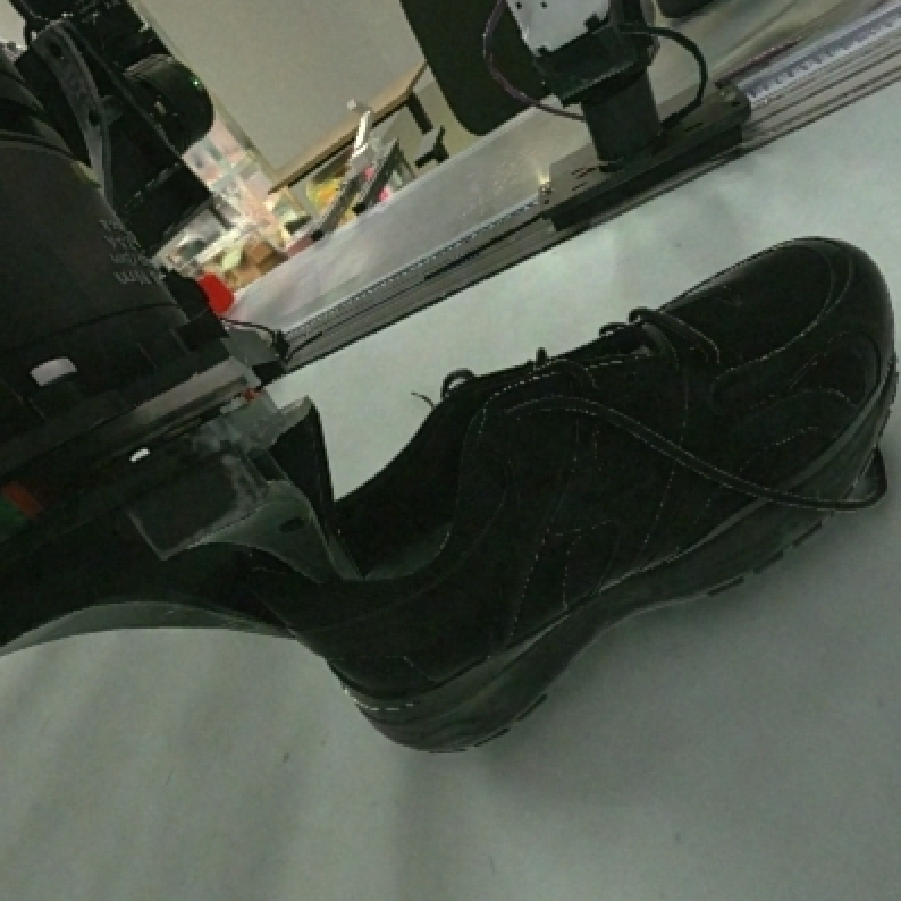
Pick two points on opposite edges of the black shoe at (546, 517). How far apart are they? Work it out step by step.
Actual size ~ 24.0 cm
Endpoints: (324, 658), (891, 299)
Size in the image = sqrt((891 - 324)**2 + (658 - 299)**2) = 671 px
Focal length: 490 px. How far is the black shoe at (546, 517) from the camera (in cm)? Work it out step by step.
Distance = focal length * actual size / size in the image = 490 * 24.0 / 671 = 17.5 cm
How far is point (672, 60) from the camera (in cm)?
63.7
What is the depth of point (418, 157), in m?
1.520
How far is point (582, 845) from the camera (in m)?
0.191
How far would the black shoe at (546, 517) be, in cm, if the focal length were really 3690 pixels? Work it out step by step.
Distance = focal length * actual size / size in the image = 3690 * 24.0 / 671 = 132.0 cm
